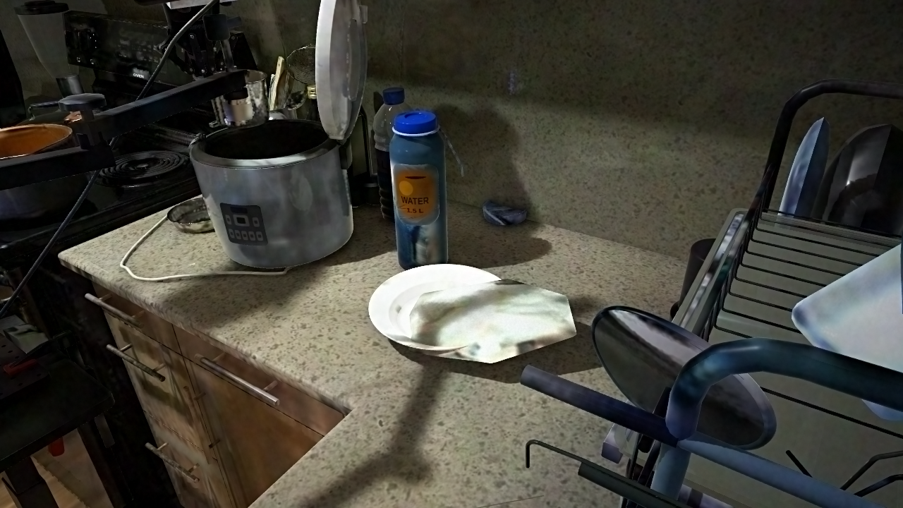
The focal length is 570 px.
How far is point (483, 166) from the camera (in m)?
1.222
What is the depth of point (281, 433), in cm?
100.3
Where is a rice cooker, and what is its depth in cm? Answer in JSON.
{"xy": [245, 200], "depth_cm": 97.5}
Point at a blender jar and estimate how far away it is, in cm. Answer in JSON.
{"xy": [44, 41], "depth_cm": 169.1}
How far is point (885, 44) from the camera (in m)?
0.772
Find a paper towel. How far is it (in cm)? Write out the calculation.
Location: (522, 310)
Edges: (411, 336), (569, 308)
Size in pixels = sqrt((569 - 411)^2 + (336 - 308)^2) = 160 px
Physical size ≈ 23.4 cm
Depth = focal length * physical size / size in pixels = 570 * 23.4 / 160 = 83.4 cm
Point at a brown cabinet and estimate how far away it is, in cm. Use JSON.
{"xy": [239, 427], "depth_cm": 109.7}
